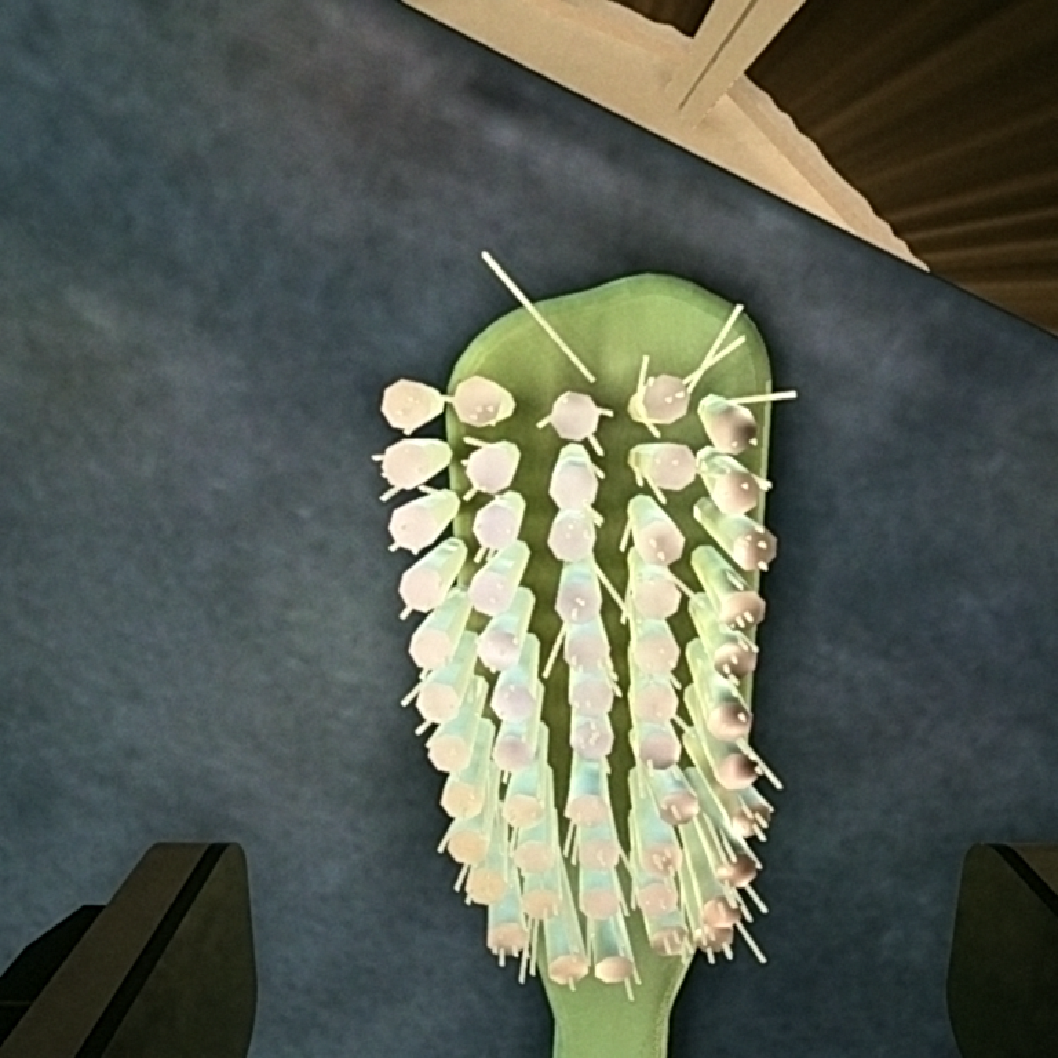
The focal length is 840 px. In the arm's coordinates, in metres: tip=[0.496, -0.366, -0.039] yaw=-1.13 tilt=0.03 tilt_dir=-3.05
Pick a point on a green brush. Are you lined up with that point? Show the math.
Green brush: pixel (642, 568)
Going straight down, the gripper lands at: (601, 904)
Error right in the image ≈ 0.003 m
Error up in the image ≈ 0.033 m
Image right, in the arm's axes = (cos(yaw), sin(yaw)) = (cos(-1.13), sin(-1.13)) = (0.427, -0.904)
Image up, in the arm's axes = (-sin(yaw), cos(yaw)) = (0.904, 0.427)
Move = error right · image right + error up · image up = 0.003 · (0.427, -0.904) + 0.033 · (0.904, 0.427) = (0.031, 0.011) m
Goal = tip + move = (0.496, -0.366) + (0.031, 0.011) = (0.527, -0.355) m
Length of the move = √(0.031² + 0.011²) = 0.033 m
Lined up (within 0.02 m)? 0.033 ≥ 0.02, so no
